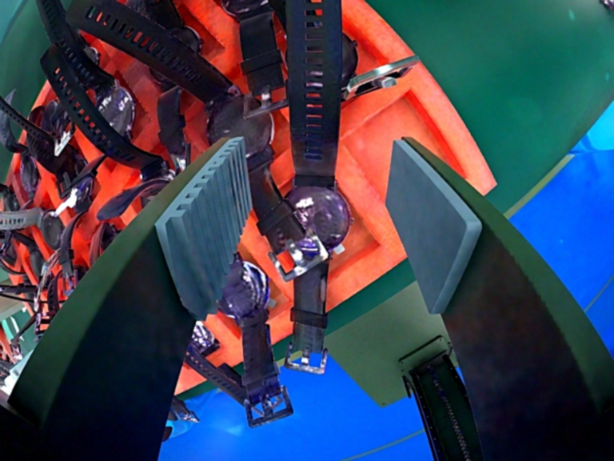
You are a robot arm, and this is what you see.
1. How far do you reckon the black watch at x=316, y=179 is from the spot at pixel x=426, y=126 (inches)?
Approximately 3.2 in.
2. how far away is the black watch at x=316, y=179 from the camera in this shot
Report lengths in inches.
I'd say 5.9 in.
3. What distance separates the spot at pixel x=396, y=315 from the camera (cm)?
About 75.3 cm from the camera.
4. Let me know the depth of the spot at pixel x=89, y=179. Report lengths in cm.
Roughly 11.5 cm.
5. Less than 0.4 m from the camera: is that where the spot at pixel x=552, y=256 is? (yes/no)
no
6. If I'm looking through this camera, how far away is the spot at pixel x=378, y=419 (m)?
The depth is 1.198 m.
